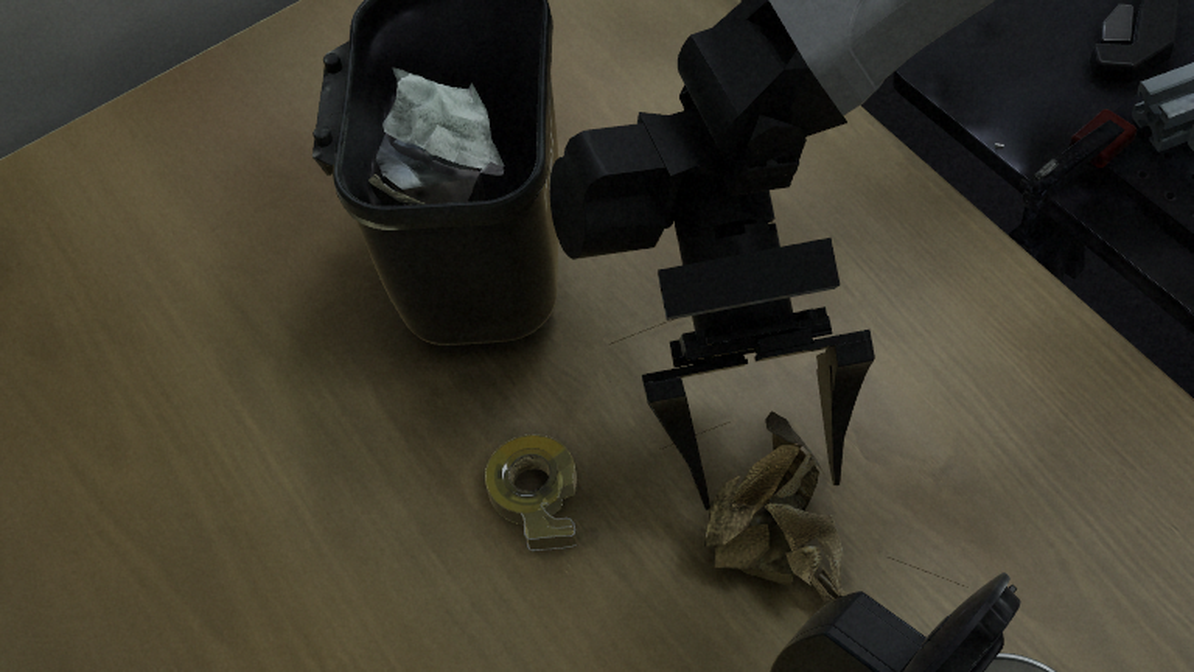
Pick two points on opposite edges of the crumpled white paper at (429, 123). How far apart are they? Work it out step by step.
Actual size ≈ 6.6 cm
Edge pixels: (387, 115), (490, 135)
Size in pixels = √((490 - 387)² + (135 - 115)²) = 105 px
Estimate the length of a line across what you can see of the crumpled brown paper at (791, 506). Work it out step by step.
Actual size ≈ 8.2 cm
Edge pixels: (768, 580), (809, 451)
Size in pixels = √((809 - 768)² + (580 - 451)²) = 135 px
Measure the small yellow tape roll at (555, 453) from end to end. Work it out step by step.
Actual size ≈ 7.5 cm
Edge pixels: (530, 434), (530, 550)
Size in pixels = 550 - 434 = 116 px
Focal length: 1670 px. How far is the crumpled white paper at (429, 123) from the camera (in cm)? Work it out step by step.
Depth = focal length × actual size / size in pixels = 1670 × 6.6 / 105 = 105.0 cm
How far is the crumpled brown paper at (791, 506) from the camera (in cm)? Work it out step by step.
Depth = focal length × actual size / size in pixels = 1670 × 8.2 / 135 = 101.4 cm
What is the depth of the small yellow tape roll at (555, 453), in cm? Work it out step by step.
Depth = focal length × actual size / size in pixels = 1670 × 7.5 / 116 = 108.0 cm
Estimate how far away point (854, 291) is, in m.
1.105
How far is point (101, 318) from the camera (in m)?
1.144
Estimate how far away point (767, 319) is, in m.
0.912
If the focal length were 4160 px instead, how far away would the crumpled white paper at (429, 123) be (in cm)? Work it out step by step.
Depth = focal length × actual size / size in pixels = 4160 × 6.6 / 105 = 261.5 cm
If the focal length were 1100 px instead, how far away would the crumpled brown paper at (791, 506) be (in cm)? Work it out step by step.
Depth = focal length × actual size / size in pixels = 1100 × 8.2 / 135 = 66.8 cm
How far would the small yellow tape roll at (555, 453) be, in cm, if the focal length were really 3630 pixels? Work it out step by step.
Depth = focal length × actual size / size in pixels = 3630 × 7.5 / 116 = 234.7 cm
